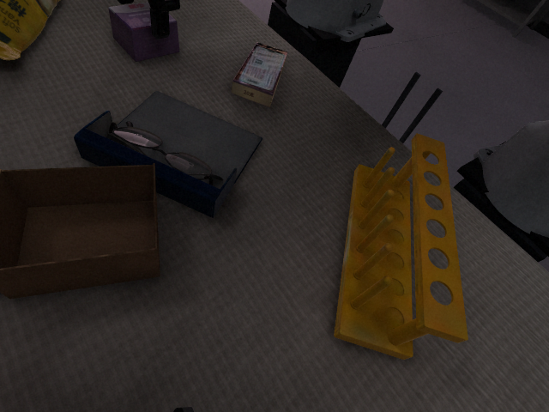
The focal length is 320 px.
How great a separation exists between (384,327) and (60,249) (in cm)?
29.9

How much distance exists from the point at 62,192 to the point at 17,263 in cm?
6.8

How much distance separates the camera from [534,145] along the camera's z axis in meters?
0.403

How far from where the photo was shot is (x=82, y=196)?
11.83 inches

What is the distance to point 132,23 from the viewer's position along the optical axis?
42.1 cm

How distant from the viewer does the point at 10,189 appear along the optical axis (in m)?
0.266

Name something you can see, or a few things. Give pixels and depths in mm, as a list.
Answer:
- brown cardboard box [46, 216]: 296 mm
- yellow rack [383, 311]: 303 mm
- eyeglasses [129, 132]: 351 mm

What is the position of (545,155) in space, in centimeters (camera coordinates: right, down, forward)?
(32.8, -6.1, 38.8)

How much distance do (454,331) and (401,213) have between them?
6.74 inches

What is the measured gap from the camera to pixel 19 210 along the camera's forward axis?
27.9 cm

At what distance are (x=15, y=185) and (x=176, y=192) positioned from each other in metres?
0.131

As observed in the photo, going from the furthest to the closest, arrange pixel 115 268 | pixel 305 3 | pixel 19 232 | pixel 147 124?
pixel 305 3 → pixel 147 124 → pixel 19 232 → pixel 115 268

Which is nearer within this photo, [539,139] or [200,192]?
[200,192]

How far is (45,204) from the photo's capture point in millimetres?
299

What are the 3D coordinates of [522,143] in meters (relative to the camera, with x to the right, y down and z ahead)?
(0.326, -0.082, 0.420)

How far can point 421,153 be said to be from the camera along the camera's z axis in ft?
1.106

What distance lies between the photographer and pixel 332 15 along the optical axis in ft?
1.923

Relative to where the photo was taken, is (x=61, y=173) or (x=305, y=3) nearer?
(x=61, y=173)
